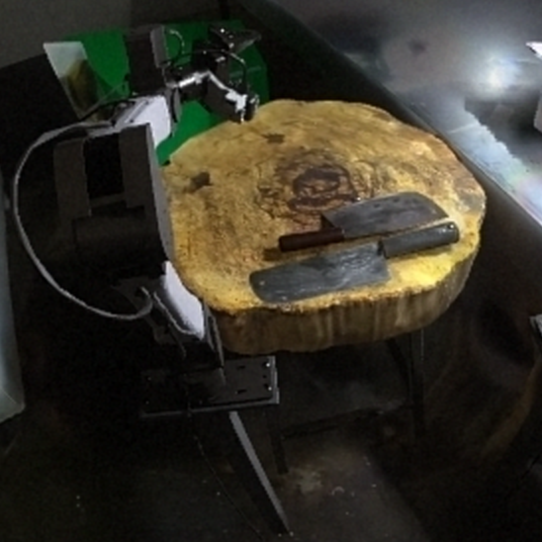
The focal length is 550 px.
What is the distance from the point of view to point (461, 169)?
108.9 centimetres

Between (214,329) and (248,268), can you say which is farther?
(248,268)

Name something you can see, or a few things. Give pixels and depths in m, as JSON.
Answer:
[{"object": "dark grey cleaver", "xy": [368, 271], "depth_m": 0.905}, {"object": "steel cleaver", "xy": [392, 218], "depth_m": 0.984}]

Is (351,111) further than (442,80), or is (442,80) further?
(442,80)

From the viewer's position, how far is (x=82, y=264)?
0.480m

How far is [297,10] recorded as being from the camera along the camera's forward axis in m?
1.715

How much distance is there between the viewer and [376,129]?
3.900 feet

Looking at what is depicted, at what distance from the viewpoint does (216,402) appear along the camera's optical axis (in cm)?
77.5

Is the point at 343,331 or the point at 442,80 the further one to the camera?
the point at 442,80

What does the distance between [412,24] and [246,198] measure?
3.116 ft

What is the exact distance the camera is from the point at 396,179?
107.2cm

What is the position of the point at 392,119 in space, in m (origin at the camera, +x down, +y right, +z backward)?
(-0.352, 0.275, -1.213)

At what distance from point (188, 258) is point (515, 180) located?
26.35 inches

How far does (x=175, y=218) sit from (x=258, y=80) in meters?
1.470

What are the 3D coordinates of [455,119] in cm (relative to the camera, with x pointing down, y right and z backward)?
(-35.8, 42.6, -120.0)

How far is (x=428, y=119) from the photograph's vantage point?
120.9 centimetres

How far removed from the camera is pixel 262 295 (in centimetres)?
90.5

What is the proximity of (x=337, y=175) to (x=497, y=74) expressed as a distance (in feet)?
2.074
